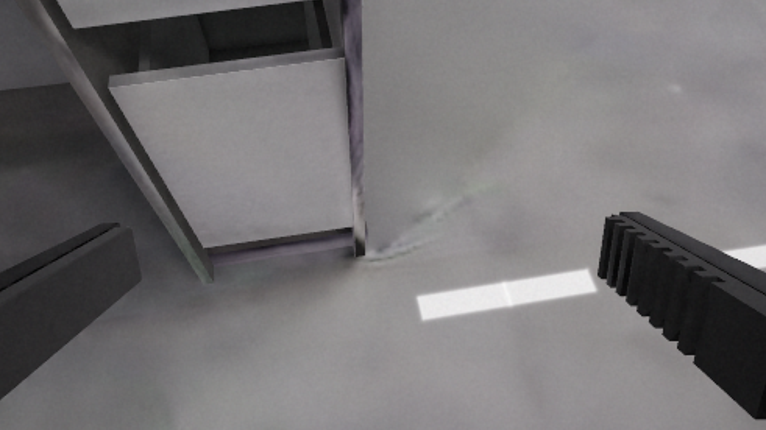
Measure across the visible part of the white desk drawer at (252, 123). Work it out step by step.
Physical size ≈ 19.7 cm
Edges: (138, 138), (347, 112)
Size in the image = sqrt((347 - 138)^2 + (138 - 112)^2) = 211 px
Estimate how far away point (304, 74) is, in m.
0.433
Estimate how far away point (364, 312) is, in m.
0.685
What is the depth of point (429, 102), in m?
0.880
